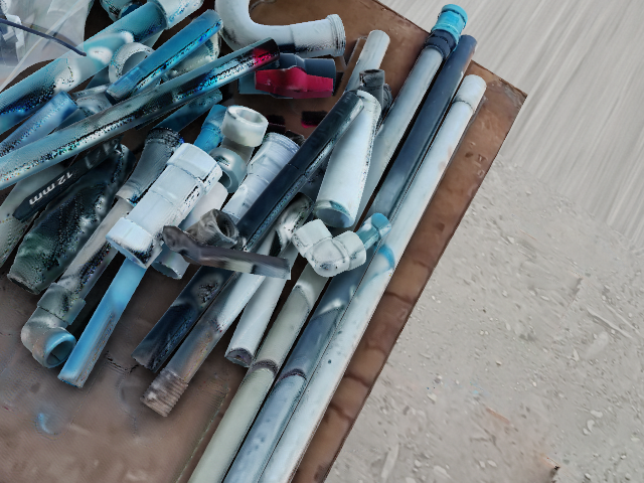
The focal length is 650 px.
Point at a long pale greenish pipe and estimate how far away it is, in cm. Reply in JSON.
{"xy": [265, 374], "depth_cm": 51.2}
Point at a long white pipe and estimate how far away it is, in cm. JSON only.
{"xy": [284, 460], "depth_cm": 49.4}
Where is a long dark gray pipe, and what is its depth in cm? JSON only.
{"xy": [339, 296], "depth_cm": 54.9}
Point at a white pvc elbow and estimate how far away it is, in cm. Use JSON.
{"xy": [315, 233], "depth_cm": 53.1}
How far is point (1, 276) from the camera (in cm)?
52.0
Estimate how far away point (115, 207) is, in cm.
52.8
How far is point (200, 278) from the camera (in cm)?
51.2
